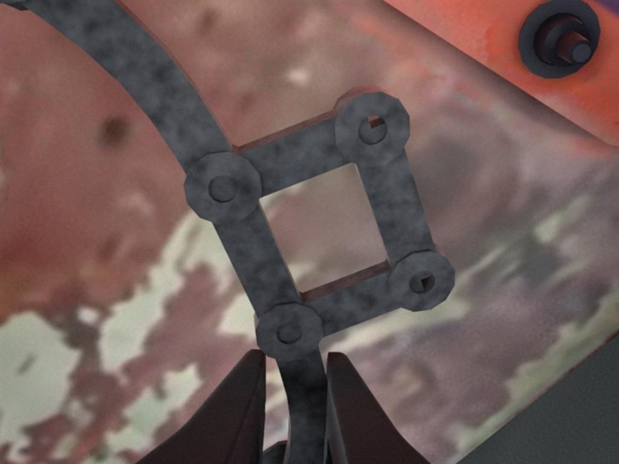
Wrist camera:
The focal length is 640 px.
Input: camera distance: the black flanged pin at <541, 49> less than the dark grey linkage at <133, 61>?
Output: no
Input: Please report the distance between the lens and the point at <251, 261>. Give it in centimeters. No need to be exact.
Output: Its depth is about 9 cm.
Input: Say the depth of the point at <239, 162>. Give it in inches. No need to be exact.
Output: Estimated at 3 in.
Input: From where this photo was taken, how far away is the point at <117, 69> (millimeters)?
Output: Maybe 81 mm.
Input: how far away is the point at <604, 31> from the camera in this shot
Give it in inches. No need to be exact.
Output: 5 in from the camera.
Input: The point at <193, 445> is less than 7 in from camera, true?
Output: yes
